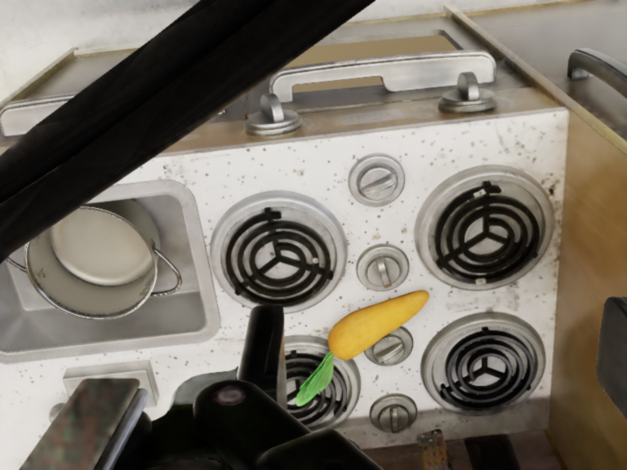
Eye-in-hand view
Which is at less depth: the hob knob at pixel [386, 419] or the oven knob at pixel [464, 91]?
The oven knob is closest.

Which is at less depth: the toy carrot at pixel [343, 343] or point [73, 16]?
The toy carrot at pixel [343, 343] is closest.

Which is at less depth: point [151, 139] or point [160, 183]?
Point [151, 139] is closest.

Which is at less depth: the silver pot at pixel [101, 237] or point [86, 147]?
Point [86, 147] is closest.

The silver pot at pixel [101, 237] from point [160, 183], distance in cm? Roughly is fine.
Approximately 14 centimeters.

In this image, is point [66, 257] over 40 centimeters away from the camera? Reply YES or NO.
YES

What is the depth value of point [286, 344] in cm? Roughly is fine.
The camera is 73 centimeters from point [286, 344].

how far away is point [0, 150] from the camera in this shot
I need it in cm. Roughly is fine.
Approximately 72 centimeters.

